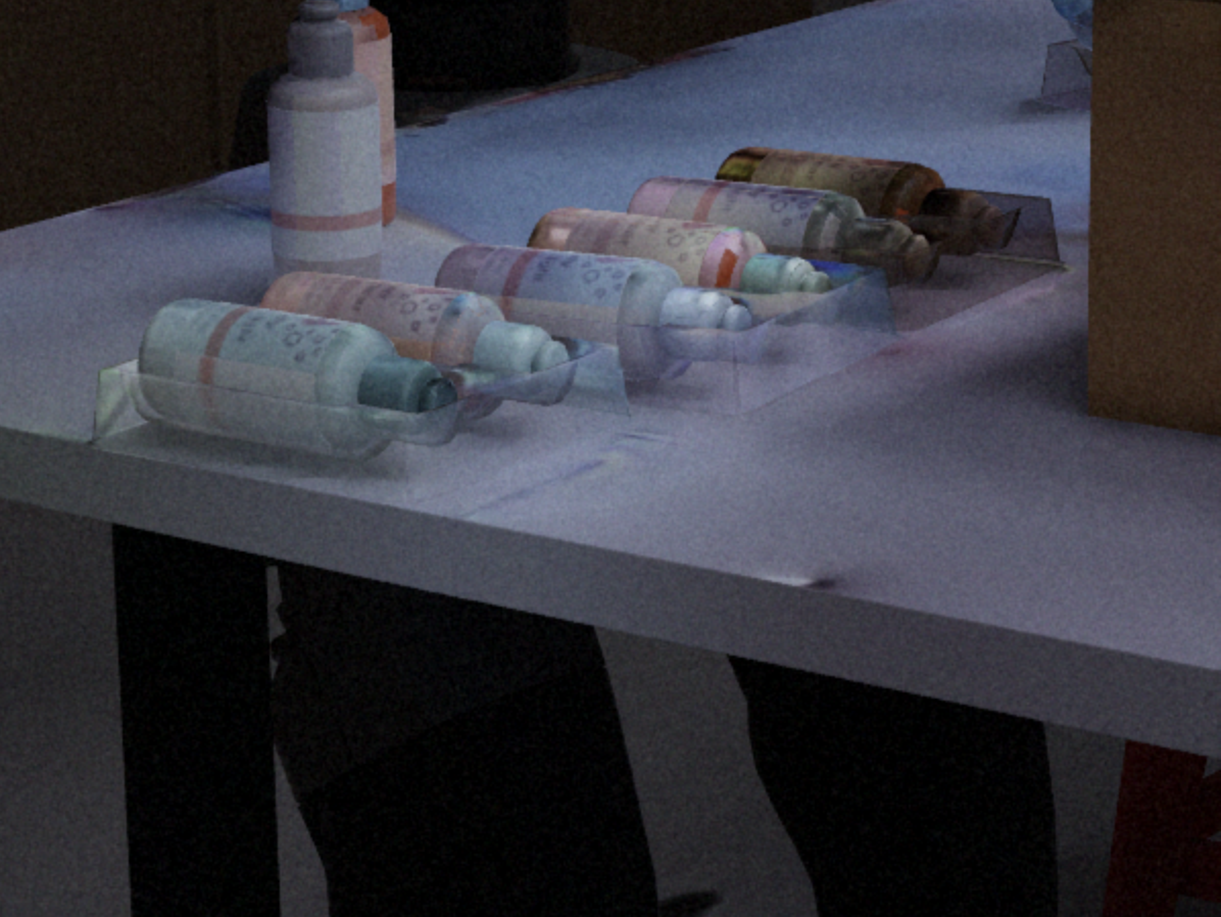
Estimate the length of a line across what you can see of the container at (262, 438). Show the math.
Real size ≈ 12.3 cm
Edges: (86, 441), (628, 411)
Apparent size = sqrt((628 - 86)^2 + (441 - 411)^2) = 543 px
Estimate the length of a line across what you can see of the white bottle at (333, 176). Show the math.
Real size ≈ 2.8 cm
Edges: (270, 178), (381, 175)
Apparent size = sqrt((381 - 270)^2 + (178 - 175)^2) = 111 px
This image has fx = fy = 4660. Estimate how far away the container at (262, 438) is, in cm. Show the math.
Depth = focal length * real size / apparent size = 4660 * 12.3 / 543 = 105.6 cm
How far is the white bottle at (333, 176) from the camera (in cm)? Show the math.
Depth = focal length * real size / apparent size = 4660 * 2.8 / 111 = 117.5 cm
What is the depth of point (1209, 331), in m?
1.030
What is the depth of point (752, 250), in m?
1.116
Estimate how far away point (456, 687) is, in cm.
147.0
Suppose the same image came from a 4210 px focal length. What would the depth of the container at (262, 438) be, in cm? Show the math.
Depth = focal length * real size / apparent size = 4210 * 12.3 / 543 = 95.4 cm
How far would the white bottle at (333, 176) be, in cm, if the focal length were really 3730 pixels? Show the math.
Depth = focal length * real size / apparent size = 3730 * 2.8 / 111 = 94.1 cm
